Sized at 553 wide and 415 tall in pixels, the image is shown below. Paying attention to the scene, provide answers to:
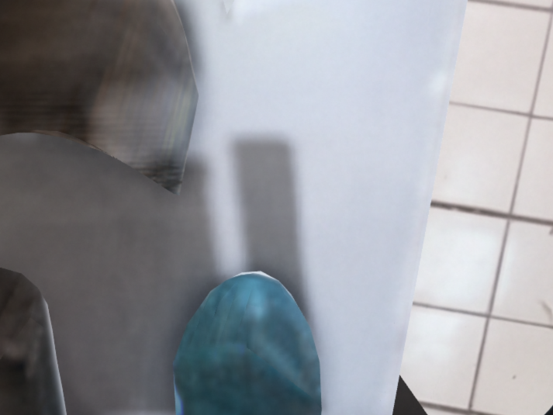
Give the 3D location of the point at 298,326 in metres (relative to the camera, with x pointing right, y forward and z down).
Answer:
(0.008, 0.161, 0.043)

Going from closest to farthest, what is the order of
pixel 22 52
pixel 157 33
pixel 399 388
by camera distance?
pixel 22 52, pixel 157 33, pixel 399 388

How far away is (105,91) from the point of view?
0.124m

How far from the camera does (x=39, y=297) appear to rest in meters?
0.126

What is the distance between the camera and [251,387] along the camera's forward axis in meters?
0.148

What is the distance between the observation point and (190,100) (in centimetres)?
16.0

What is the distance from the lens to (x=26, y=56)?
0.106 m

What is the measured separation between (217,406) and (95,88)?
10.9 cm

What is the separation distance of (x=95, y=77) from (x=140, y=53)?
22mm

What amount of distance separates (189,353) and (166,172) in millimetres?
64

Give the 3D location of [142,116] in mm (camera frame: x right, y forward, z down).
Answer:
(-42, 137, -29)

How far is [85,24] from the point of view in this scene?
12.0 cm

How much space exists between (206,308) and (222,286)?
0.033 feet

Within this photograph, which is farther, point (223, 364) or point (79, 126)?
point (223, 364)

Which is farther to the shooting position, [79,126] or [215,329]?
[215,329]

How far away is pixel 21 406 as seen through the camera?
0.378 ft

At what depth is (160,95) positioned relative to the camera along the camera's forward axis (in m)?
0.145

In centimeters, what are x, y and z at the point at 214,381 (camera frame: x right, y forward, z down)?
(-2.1, 15.0, 5.9)

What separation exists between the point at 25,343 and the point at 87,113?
0.066m

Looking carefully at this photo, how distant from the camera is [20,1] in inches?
4.21

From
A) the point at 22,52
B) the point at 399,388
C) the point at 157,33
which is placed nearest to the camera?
the point at 22,52

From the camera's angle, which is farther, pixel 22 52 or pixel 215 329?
pixel 215 329
